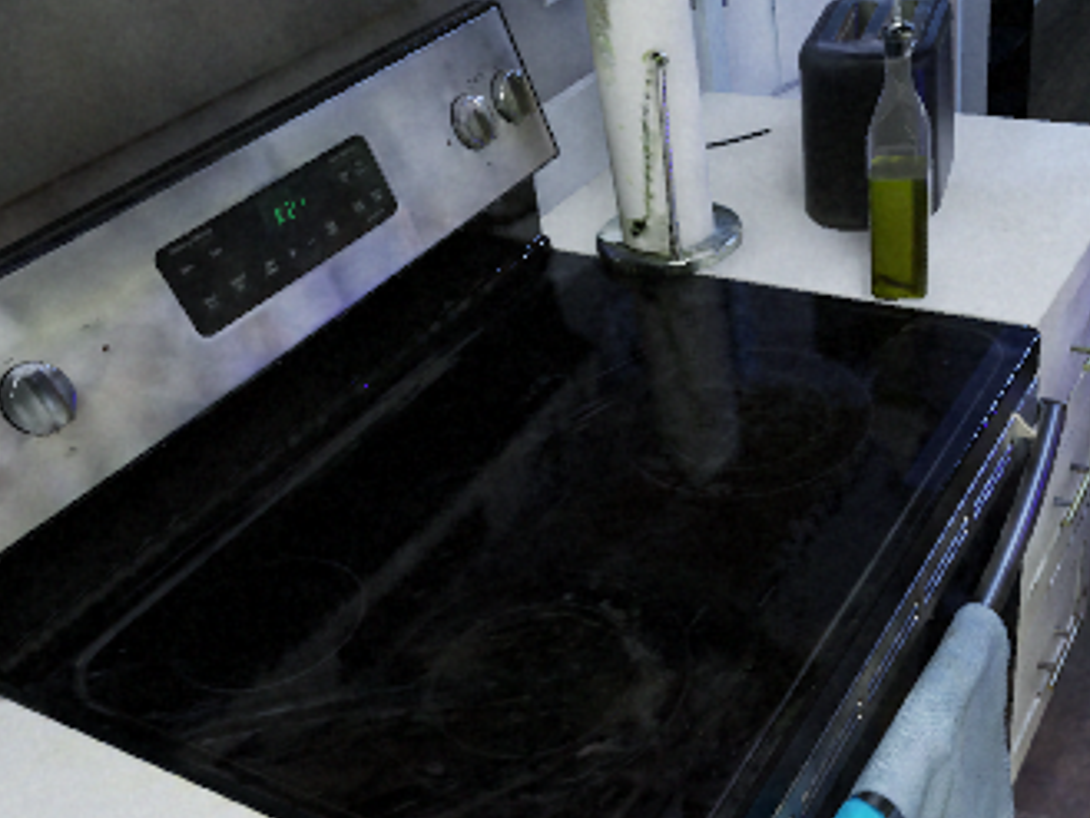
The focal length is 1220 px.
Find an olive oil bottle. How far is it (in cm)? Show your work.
Position in the image: (906, 137)
Edges: (899, 60), (899, 300)
Size in pixels = 300 − 60 = 240 px
True size ≈ 23.0 cm
Distance = focal length × true size ÷ size in pixels = 1220 × 23.0 ÷ 240 = 116.9 cm
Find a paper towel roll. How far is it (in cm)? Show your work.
Position in the image: (614, 24)
Edges: (599, 106), (698, 93)
Size in pixels = √((698 − 599)² + (106 − 93)²) = 100 px
True size ≈ 10.3 cm
Distance = focal length × true size ÷ size in pixels = 1220 × 10.3 ÷ 100 = 125.7 cm
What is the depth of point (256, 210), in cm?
100.1
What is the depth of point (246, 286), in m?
0.996
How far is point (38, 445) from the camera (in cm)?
87.3
